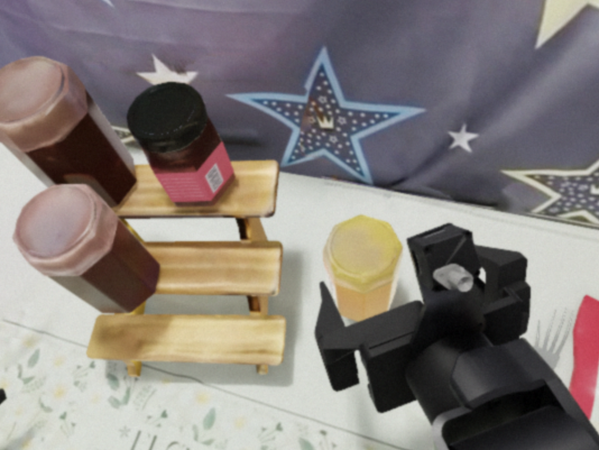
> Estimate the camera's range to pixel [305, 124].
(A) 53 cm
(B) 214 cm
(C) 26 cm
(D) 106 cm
A
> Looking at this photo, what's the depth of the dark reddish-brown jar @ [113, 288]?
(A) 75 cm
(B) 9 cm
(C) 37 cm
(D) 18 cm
C
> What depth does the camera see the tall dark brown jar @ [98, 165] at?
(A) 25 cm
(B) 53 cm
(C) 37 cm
C
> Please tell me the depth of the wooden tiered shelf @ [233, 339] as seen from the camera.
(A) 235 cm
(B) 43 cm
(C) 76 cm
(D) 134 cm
B
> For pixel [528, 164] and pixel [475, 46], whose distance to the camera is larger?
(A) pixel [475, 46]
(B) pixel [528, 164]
B
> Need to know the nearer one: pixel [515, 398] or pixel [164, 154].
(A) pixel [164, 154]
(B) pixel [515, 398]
B
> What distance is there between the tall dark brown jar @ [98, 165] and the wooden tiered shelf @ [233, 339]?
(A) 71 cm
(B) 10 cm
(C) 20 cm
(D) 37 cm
C
